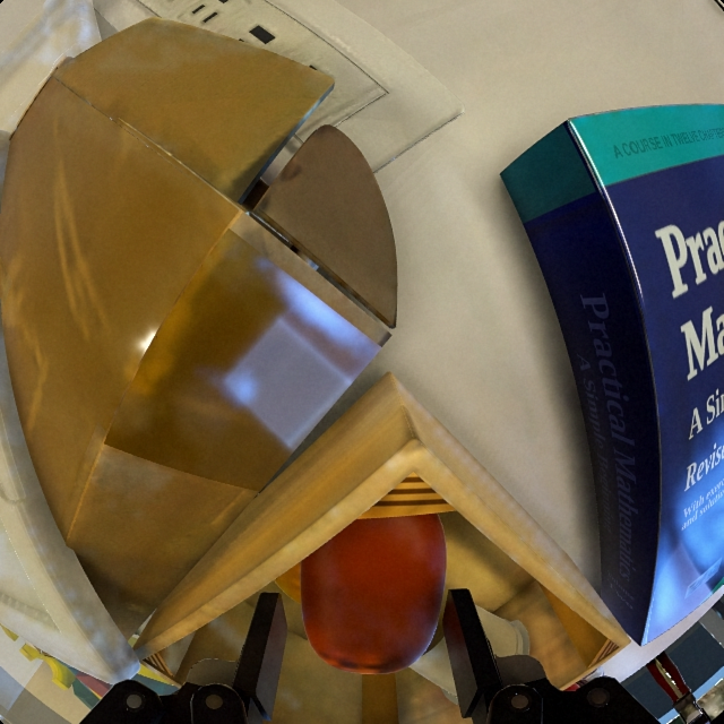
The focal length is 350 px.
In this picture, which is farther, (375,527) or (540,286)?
(540,286)

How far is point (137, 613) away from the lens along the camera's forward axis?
9.4 centimetres

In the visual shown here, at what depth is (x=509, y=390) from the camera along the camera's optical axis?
12.1 centimetres

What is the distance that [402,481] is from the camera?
0.201 feet

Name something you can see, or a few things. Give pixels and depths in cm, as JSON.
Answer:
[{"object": "brown cardboard packaging", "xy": [134, 161], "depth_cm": 5.4}]

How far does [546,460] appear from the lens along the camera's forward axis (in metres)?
0.126

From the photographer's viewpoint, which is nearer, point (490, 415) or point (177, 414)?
point (177, 414)

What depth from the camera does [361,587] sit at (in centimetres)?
9.1

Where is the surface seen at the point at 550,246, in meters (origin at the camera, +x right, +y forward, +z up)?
(0.062, 0.100, 0.038)

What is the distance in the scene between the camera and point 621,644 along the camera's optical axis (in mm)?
73

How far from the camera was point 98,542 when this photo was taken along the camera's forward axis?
69mm

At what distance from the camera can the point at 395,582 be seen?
9.1cm

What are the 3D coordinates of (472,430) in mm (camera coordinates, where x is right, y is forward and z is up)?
(41, 124, -25)

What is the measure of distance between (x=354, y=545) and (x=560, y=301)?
0.345 ft

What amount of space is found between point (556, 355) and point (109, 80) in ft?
0.568

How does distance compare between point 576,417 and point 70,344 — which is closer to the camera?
point 70,344

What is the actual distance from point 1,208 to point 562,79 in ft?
0.716

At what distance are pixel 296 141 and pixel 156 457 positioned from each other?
0.108 meters
